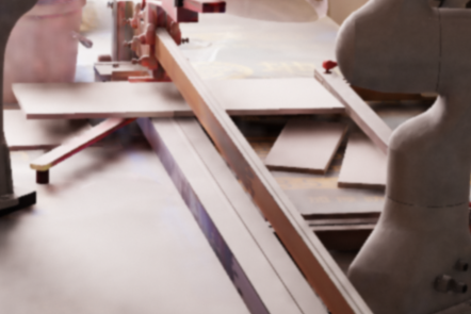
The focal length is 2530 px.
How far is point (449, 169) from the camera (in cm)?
324.0
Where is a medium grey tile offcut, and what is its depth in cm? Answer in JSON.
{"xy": [293, 142], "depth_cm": 406.2}
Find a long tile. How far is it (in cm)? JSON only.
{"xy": [67, 102], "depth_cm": 411.0}
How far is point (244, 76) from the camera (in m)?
4.49
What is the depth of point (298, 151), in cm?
401.8
